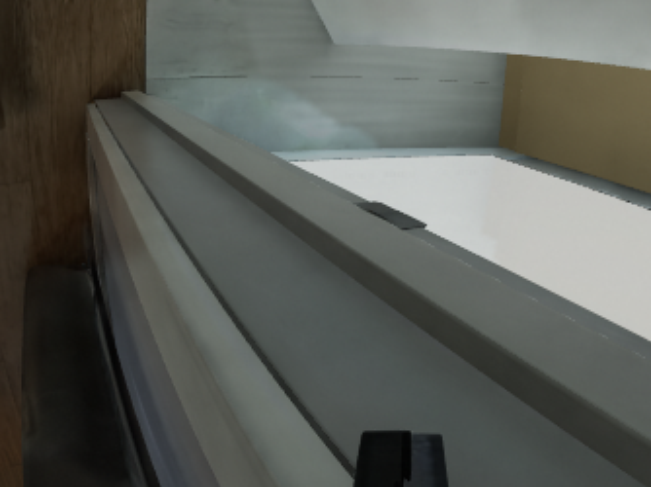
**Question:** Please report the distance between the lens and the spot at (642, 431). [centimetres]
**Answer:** 12.1

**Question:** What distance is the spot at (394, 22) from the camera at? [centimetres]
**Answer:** 97.7

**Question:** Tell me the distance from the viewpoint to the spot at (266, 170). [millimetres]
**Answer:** 399

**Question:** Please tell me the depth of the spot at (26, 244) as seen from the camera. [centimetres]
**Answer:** 111.9

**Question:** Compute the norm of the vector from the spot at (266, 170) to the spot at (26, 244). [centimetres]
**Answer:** 94.2

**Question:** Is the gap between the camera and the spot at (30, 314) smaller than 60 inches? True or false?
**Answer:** true

